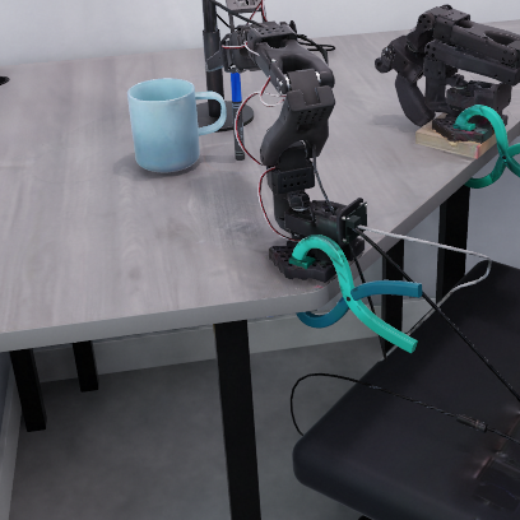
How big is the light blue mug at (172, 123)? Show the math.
True size ~ 13.3 cm
Edges: (131, 129), (225, 117)
Size in the image = sqrt((225 - 131)**2 + (129 - 117)**2) = 95 px
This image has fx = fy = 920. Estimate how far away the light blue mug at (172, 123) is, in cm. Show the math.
Distance = focal length * true size / size in the image = 920 * 13.3 / 95 = 128.8 cm
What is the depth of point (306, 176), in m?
1.07
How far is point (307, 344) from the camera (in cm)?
218.9
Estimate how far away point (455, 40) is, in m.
1.30
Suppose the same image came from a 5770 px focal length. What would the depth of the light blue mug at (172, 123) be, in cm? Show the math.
Distance = focal length * true size / size in the image = 5770 * 13.3 / 95 = 807.8 cm
